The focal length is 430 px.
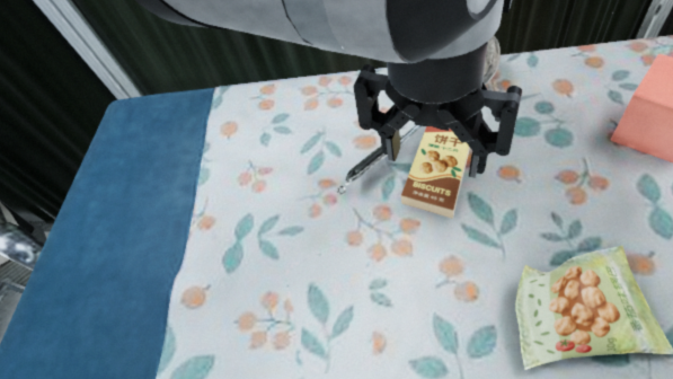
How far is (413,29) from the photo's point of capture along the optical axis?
15.9 centimetres

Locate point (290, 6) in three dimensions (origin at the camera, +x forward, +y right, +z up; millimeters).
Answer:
(170, -17, 71)

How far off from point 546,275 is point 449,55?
22.4 centimetres

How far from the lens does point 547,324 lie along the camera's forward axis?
1.148 feet

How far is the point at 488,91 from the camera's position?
33.9cm

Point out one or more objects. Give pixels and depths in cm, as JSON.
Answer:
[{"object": "green yellow snack bag", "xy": [604, 292], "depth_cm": 35.0}, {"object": "silver ladle", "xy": [371, 162], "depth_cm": 47.0}]

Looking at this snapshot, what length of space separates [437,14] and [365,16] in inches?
1.05

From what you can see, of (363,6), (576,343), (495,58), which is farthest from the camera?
(495,58)

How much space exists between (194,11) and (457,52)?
15.8 cm

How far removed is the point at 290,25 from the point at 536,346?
320mm

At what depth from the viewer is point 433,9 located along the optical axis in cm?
15.4

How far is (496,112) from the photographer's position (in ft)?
1.124

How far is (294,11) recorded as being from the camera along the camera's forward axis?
171 mm

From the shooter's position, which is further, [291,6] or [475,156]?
[475,156]

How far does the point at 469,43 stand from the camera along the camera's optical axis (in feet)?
0.884

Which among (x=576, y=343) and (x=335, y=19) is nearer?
(x=335, y=19)

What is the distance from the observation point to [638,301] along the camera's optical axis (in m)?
0.355

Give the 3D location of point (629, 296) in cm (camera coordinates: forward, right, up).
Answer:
(35.6, 25.1, -9.1)
